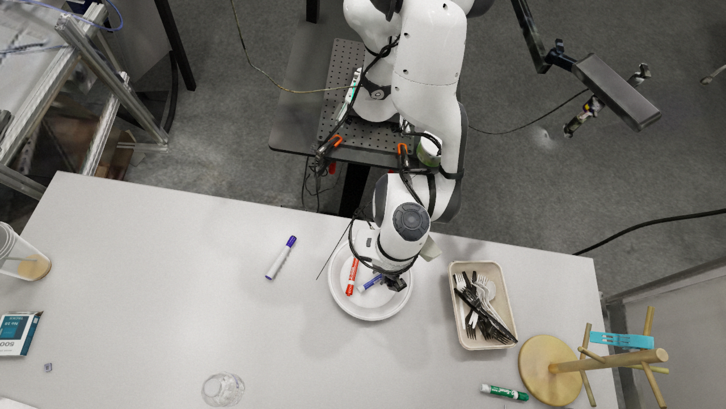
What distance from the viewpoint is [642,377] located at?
1.555 m

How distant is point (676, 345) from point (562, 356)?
805mm

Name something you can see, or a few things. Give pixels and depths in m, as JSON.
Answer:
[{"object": "wooden mug tree", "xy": [553, 383], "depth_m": 0.953}, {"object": "blue clip", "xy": [633, 339], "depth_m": 0.724}, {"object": "black plastic fork", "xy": [492, 328], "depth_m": 0.978}, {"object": "green marker", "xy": [500, 392], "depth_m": 0.922}]

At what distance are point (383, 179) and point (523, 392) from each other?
63.2 centimetres

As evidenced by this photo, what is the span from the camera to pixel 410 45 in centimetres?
58.4

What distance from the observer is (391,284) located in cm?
94.8

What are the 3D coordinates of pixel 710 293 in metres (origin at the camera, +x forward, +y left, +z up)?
(1.341, -1.206, -0.308)

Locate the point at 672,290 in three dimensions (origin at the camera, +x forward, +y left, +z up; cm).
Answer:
(147.2, -117.9, -32.8)

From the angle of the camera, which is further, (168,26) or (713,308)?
(168,26)

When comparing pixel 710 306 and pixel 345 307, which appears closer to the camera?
pixel 345 307

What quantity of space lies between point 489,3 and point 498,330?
744 millimetres

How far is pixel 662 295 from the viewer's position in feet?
5.014

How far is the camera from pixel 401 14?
614mm

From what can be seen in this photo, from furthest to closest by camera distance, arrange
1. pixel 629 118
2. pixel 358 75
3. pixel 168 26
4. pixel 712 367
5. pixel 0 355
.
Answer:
pixel 168 26 → pixel 712 367 → pixel 358 75 → pixel 0 355 → pixel 629 118

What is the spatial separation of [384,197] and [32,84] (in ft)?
3.801

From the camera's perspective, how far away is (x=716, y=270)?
131.1cm

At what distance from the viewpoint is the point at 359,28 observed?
931 millimetres

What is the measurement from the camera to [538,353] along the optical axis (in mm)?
981
